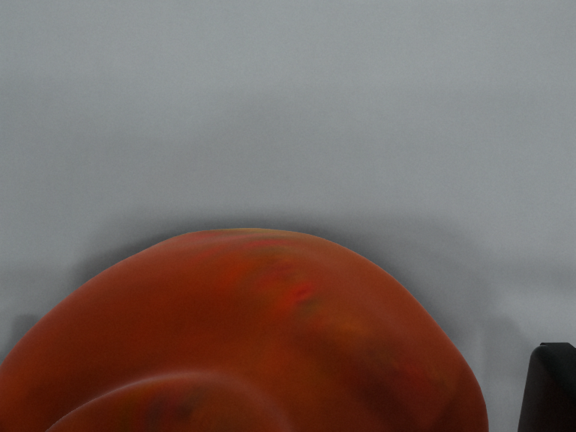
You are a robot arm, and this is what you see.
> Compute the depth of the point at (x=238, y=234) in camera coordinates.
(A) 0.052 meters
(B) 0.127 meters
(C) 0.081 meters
B
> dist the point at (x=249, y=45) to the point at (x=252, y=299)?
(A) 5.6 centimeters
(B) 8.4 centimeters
B
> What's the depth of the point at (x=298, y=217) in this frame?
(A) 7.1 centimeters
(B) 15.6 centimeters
B
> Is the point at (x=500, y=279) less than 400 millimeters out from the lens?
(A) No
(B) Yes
B
